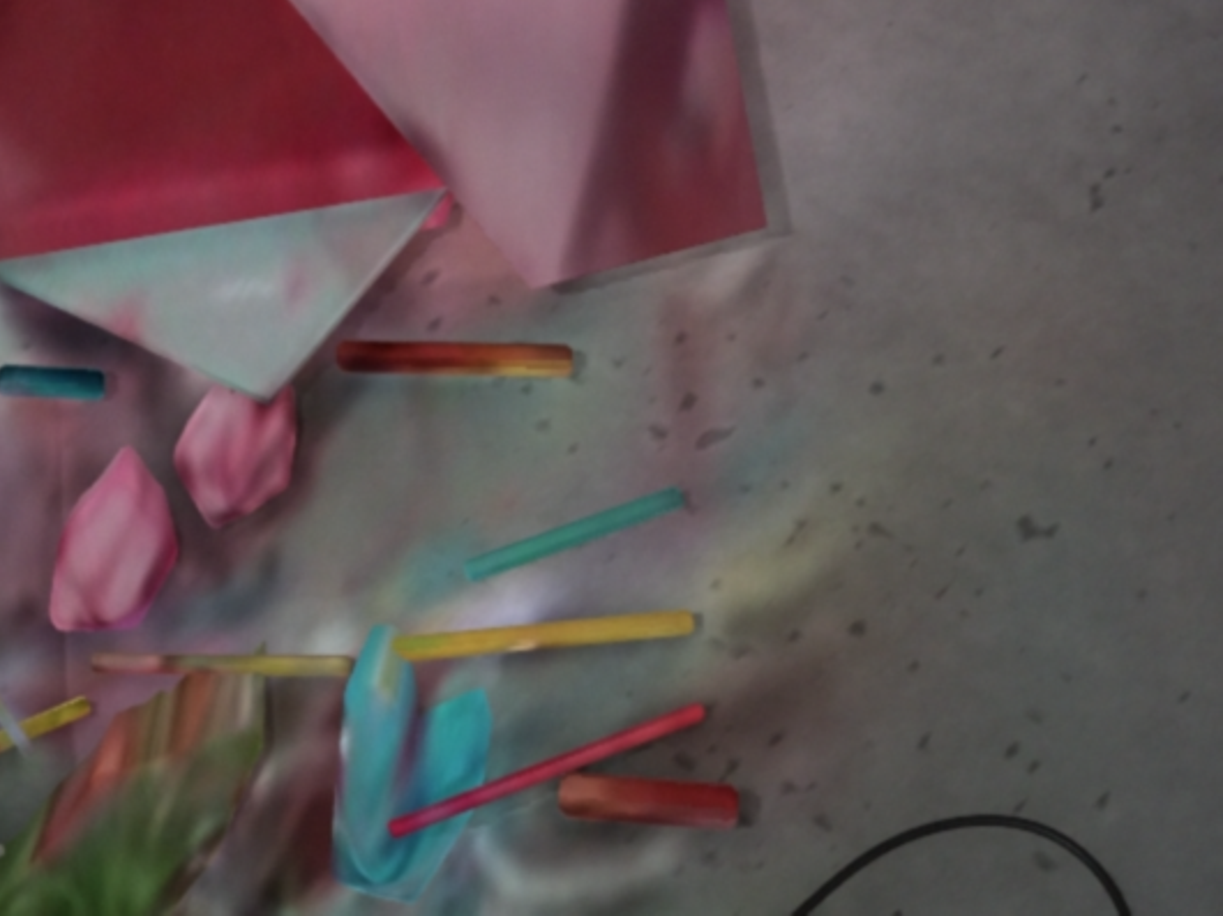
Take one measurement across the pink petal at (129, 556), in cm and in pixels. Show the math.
True size ≈ 4.0 cm
Edges: (67, 522), (165, 577)
Apparent size = √((165 - 67)² + (577 - 522)²) = 112 px
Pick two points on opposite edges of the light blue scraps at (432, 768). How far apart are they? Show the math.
True size ≈ 5.1 cm
Edges: (339, 756), (484, 776)
Apparent size = √((484 - 339)² + (776 - 756)²) = 146 px
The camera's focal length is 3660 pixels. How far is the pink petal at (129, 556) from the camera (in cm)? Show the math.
Distance from the camera = focal length · true size / apparent size = 3660 · 4.0 / 112 = 130.7 cm
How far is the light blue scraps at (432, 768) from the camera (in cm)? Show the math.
Distance from the camera = focal length · true size / apparent size = 3660 · 5.1 / 146 = 127.8 cm
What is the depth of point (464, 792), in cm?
122.1
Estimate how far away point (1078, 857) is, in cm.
122.5
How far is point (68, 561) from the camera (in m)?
1.282
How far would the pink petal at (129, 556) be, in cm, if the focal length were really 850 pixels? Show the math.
Distance from the camera = focal length · true size / apparent size = 850 · 4.0 / 112 = 30.4 cm
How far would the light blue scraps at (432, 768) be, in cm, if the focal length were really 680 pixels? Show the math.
Distance from the camera = focal length · true size / apparent size = 680 · 5.1 / 146 = 23.8 cm
